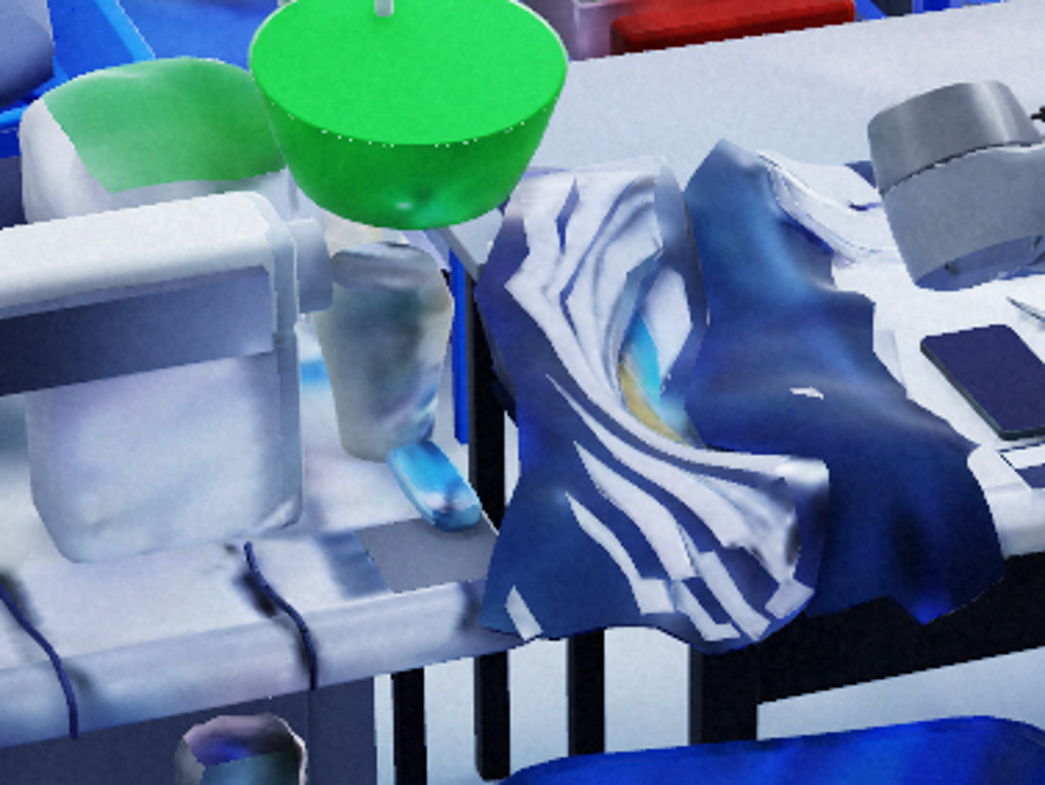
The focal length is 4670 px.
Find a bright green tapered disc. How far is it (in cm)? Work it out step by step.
Position in the image: (389, 137)
Edges: (266, 115), (551, 115)
Span in the image = 551 - 266 = 285 px
Physical span ≈ 20.3 cm
Depth = focal length * physical span / span in the image = 4670 * 20.3 / 285 = 332.6 cm
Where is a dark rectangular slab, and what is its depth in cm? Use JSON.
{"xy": [1029, 400], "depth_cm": 342.3}
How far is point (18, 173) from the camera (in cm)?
381.2
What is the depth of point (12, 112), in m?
4.270
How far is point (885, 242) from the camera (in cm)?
364.8
